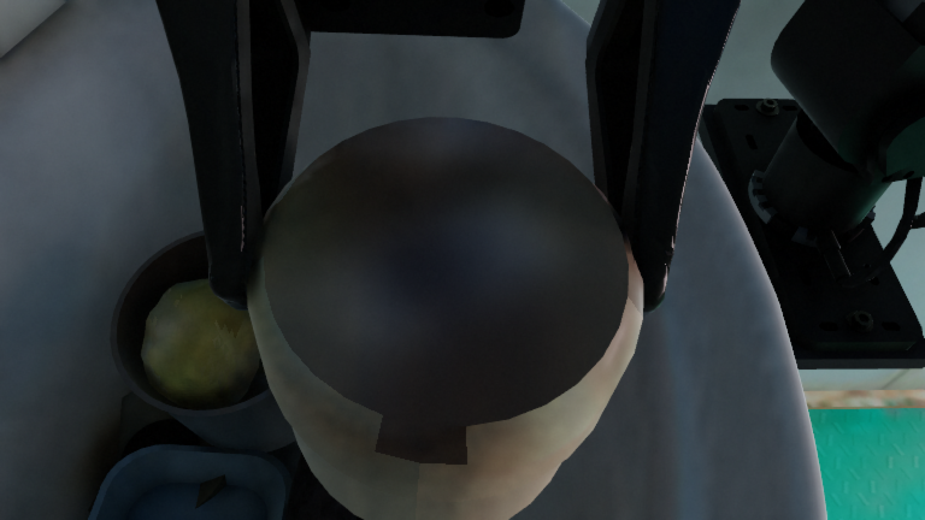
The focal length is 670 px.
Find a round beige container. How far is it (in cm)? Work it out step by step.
Pixel: (428, 336)
Edges: (250, 318), (642, 318)
Apparent size = 642 - 250 = 392 px
Real size ≈ 5.6 cm
Distance = focal length · real size / apparent size = 670 · 5.6 / 392 = 9.6 cm
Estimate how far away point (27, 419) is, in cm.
29.7
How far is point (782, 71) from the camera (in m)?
0.355
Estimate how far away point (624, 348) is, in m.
0.093
